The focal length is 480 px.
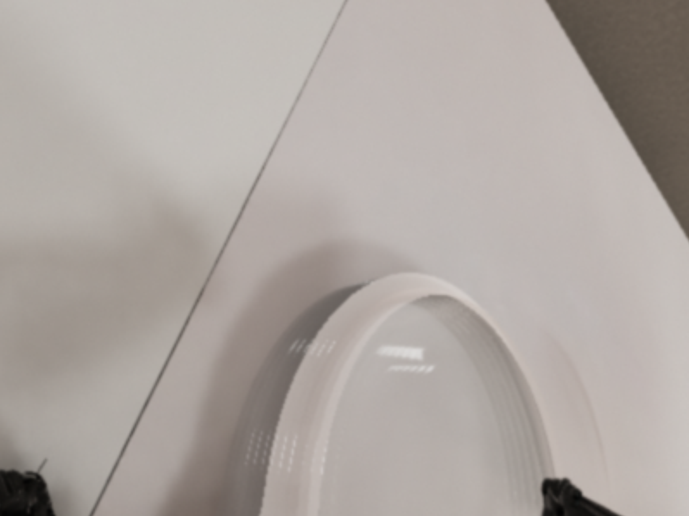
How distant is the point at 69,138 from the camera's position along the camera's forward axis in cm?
11.6

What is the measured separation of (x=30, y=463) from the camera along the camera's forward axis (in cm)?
9.6

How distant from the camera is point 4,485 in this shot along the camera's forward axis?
0.073 metres

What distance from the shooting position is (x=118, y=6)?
134 mm

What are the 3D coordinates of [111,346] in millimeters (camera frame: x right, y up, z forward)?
(-58, -22, 113)

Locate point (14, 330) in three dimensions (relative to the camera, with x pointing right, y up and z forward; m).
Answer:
(-0.073, -0.016, 0.099)

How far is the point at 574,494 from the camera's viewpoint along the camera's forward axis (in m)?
0.085

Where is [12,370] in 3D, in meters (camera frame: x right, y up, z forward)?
(-0.072, -0.024, 0.097)

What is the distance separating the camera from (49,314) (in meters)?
0.104

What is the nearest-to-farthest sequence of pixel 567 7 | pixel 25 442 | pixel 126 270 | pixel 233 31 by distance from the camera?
1. pixel 25 442
2. pixel 126 270
3. pixel 233 31
4. pixel 567 7

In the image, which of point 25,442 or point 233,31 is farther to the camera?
point 233,31

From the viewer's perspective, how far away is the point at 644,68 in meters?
0.492

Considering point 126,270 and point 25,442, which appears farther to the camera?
point 126,270

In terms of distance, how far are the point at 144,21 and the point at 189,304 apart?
88 mm

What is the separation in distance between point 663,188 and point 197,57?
0.614 meters

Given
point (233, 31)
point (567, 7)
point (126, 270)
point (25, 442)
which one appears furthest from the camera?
point (567, 7)

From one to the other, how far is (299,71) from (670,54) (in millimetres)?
444

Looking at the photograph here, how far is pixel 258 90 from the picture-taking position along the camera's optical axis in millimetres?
168

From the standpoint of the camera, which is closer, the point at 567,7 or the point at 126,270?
the point at 126,270

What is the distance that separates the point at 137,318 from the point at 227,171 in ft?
0.183

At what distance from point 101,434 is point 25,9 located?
10.8 centimetres

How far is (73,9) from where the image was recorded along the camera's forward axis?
124 millimetres

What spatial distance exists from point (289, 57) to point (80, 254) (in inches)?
4.50
